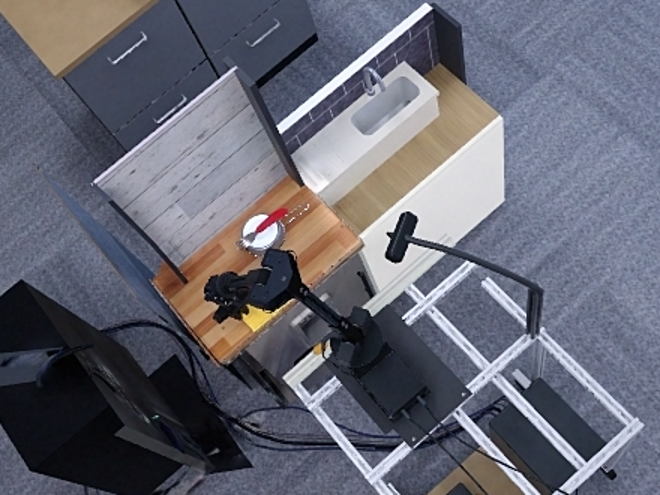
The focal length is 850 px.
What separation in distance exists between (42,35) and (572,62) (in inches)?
60.03

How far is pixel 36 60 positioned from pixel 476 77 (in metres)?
1.537

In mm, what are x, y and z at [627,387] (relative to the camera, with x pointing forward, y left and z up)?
(2187, -771, -364)

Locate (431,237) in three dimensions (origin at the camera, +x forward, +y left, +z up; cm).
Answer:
(224.6, -26.8, 2.5)

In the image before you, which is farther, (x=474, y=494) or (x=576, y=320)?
(x=576, y=320)

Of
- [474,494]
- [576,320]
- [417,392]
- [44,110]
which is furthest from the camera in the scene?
[44,110]

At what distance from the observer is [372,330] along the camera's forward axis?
1645mm

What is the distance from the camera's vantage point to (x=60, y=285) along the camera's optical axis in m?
2.638

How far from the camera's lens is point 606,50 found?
8.454ft

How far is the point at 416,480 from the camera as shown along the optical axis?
7.222 ft

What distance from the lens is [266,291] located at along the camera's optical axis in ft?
4.609

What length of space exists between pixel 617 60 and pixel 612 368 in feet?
3.115

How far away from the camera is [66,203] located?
1766 mm

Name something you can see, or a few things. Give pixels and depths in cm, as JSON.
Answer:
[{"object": "silver metal vessel", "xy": [269, 239], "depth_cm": 184.7}]

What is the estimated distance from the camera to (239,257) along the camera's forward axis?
1877mm

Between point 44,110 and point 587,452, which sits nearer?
point 587,452

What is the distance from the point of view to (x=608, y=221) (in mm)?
2369

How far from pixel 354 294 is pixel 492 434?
1.508ft
